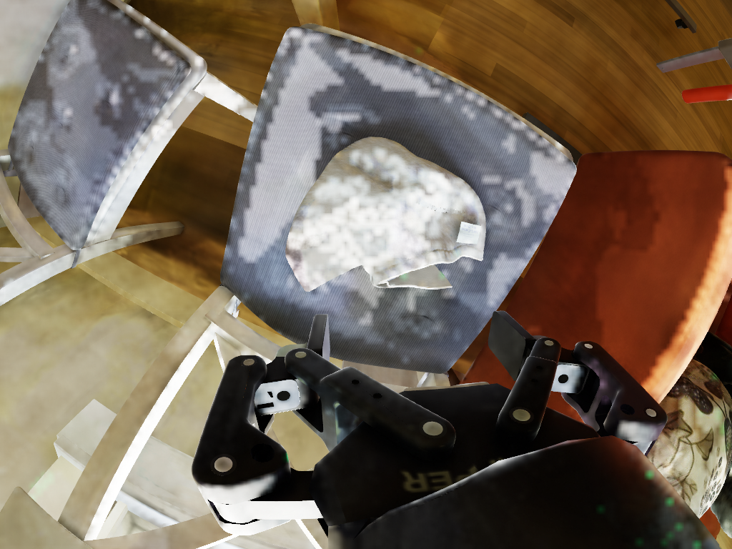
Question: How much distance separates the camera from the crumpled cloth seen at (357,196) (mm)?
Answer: 286 mm

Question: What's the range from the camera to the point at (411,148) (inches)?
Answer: 14.1 in

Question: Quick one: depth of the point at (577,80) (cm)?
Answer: 74.1 cm

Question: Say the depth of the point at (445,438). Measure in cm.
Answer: 6.5 cm

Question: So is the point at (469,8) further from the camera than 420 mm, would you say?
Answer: Yes

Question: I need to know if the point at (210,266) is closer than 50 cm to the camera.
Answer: No

